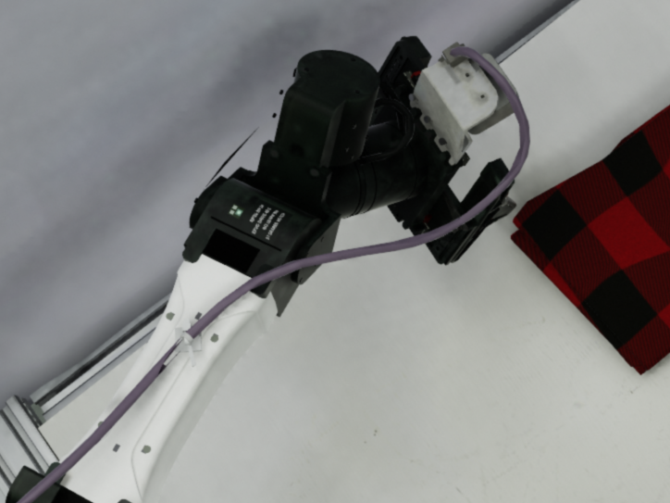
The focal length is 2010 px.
Looking at the spot at [617, 301] and the spot at [216, 270], what sits nearer the lens is the spot at [216, 270].
In this image, the depth of the spot at [428, 367] is roughly 1.7 m.
From the camera, the spot at [68, 431] is more distant than the spot at [357, 191] by 0.3 m.
The spot at [410, 268] lies at roughly 1.7 m from the camera.
The Euclidean distance from the spot at [68, 431] to the spot at [617, 301] measures 0.5 m.
A straight line from the spot at [410, 268] to the spot at [216, 270] would be 0.4 m long.
The estimated depth of the spot at [174, 414] from the camera is 1.3 m.
